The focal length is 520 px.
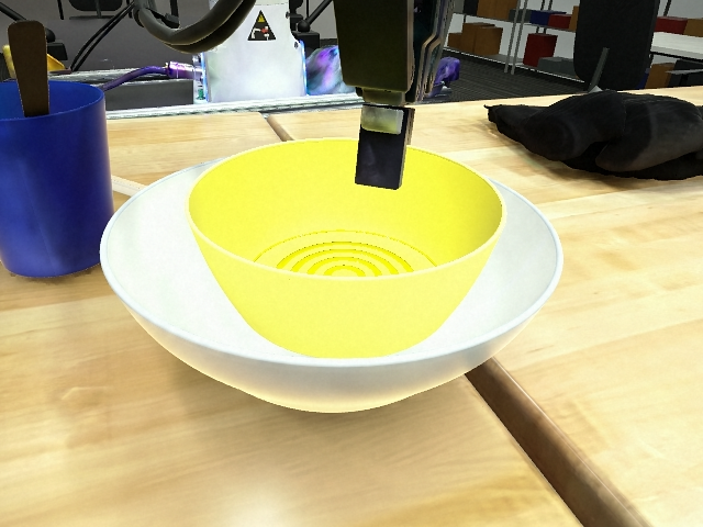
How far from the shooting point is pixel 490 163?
50.2 centimetres

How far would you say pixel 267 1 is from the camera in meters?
0.698

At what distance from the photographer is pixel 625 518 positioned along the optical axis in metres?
0.188

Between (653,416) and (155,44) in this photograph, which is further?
(155,44)

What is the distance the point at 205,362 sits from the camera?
0.151m

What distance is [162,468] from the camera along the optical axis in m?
0.196

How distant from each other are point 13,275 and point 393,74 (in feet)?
0.819

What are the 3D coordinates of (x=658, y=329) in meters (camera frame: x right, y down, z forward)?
(0.165, 0.036, 0.282)

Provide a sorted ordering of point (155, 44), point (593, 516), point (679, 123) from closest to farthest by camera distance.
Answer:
point (593, 516), point (679, 123), point (155, 44)

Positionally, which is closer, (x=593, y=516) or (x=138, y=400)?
(x=593, y=516)

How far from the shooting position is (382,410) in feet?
0.740

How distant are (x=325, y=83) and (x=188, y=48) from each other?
667 mm

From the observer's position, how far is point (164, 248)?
0.228 m

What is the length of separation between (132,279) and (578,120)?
1.324ft

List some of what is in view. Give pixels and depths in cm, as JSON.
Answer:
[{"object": "black folded cloth", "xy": [597, 144], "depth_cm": 48.0}, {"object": "yellow bowl", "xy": [321, 287], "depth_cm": 15.3}]

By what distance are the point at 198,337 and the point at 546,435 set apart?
0.156m

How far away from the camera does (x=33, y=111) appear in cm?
24.9

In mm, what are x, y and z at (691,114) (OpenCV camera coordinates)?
(285, -125, 439)
